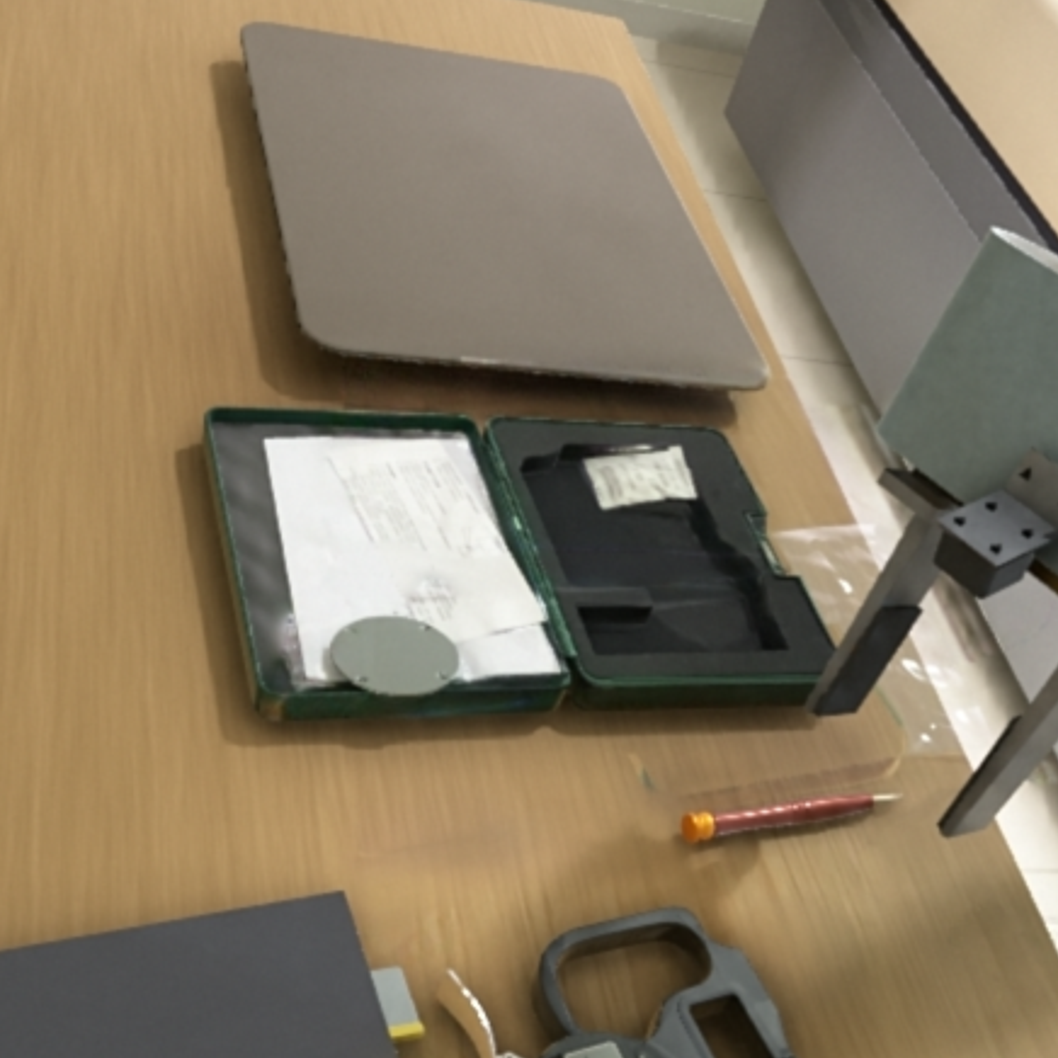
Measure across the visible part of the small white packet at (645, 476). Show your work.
Actual span ≈ 4.9 cm
Edge pixels: (592, 484), (688, 470)
Span in the image = √((688 - 592)² + (484 - 470)²) = 97 px
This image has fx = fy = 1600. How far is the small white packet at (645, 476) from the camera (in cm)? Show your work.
Distance from the camera = focal length × actual span / span in the image = 1600 × 4.9 / 97 = 80.8 cm
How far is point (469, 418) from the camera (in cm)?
76.6
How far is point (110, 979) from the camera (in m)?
0.50
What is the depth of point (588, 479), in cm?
77.7
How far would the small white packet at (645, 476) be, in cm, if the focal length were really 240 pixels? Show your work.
Distance from the camera = focal length × actual span / span in the image = 240 × 4.9 / 97 = 12.1 cm
